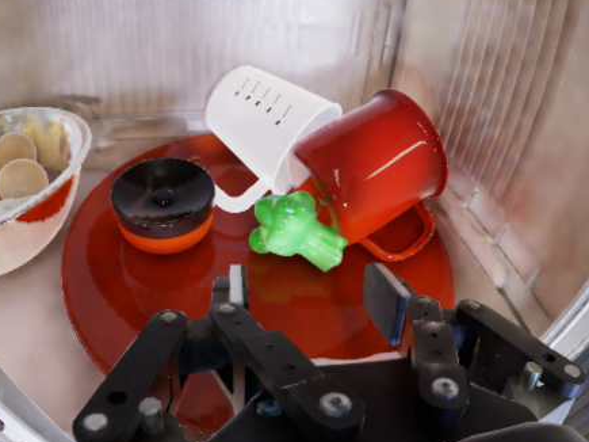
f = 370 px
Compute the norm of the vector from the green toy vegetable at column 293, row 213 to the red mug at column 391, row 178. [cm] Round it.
Around 6 centimetres.

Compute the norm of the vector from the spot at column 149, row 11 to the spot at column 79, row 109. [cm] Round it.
Around 11 centimetres.

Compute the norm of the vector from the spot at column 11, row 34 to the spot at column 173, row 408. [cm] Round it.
Around 31 centimetres.

